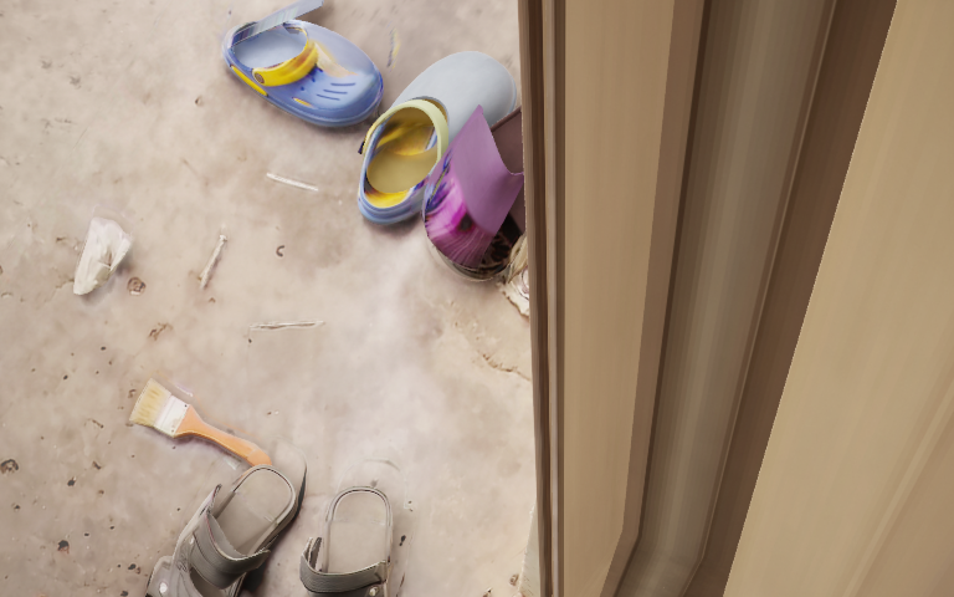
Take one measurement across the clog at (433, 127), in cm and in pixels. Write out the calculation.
True size ~ 25.1 cm
Opposite edges: (359, 208), (496, 59)
Size in the image = sqrt((496 - 359)**2 + (208 - 59)**2) = 202 px
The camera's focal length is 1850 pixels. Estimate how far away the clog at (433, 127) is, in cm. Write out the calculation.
Depth = focal length * true size / size in the image = 1850 * 25.1 / 202 = 229.9 cm
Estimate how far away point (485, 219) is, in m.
2.161
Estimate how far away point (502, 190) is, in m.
2.180
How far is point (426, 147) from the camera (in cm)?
227.0
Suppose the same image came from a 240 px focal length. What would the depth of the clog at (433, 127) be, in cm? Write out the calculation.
Depth = focal length * true size / size in the image = 240 * 25.1 / 202 = 29.8 cm
